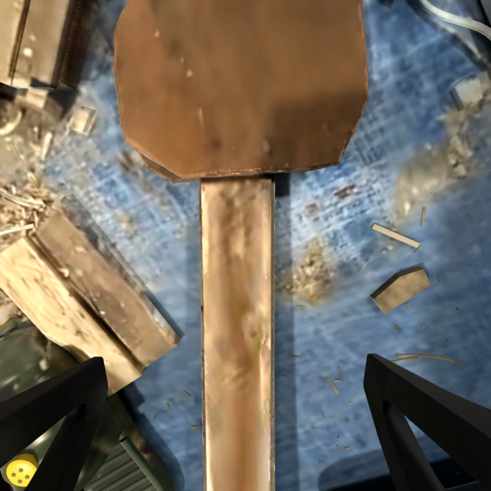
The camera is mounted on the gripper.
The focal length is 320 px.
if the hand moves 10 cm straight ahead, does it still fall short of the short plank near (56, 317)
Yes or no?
yes
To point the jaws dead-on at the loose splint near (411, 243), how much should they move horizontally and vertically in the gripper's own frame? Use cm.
right 17.1, down 2.6
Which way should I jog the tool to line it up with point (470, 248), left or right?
right
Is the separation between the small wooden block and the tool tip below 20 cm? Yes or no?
no
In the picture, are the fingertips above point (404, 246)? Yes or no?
no
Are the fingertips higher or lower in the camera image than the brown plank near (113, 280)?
lower
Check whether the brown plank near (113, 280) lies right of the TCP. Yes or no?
no
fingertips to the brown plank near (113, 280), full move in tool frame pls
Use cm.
left 12.5, down 5.9, forward 19.5
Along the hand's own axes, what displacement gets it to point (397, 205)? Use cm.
right 15.6, up 1.1, forward 22.0
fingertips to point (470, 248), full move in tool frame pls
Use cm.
right 23.4, down 3.2, forward 21.4
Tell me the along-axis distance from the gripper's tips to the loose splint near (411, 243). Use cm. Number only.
21.1
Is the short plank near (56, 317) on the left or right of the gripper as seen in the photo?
left
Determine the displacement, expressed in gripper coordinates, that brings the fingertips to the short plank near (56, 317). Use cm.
left 18.1, down 9.2, forward 18.4
